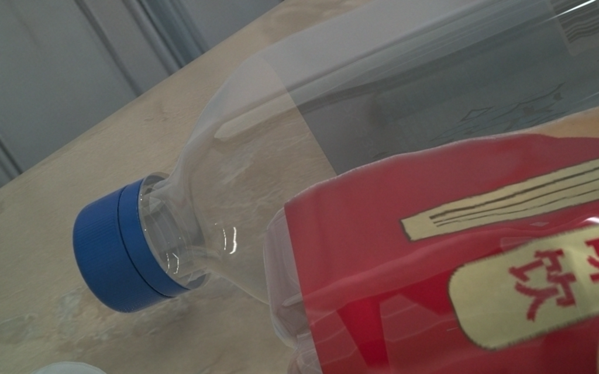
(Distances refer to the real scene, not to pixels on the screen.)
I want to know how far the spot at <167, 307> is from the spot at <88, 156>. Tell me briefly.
Estimated: 17.9 cm.
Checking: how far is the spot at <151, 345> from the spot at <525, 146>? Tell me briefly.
It's about 17.4 cm.
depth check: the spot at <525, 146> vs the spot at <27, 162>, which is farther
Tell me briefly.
It's the spot at <27, 162>.
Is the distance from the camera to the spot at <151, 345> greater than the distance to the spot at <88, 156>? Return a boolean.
False
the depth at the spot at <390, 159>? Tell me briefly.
Depth: 15.0 cm.
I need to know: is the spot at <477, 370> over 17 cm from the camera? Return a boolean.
False
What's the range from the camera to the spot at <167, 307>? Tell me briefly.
Looks like 31.1 cm.
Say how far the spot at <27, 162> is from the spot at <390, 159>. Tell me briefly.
I get 45.4 cm.
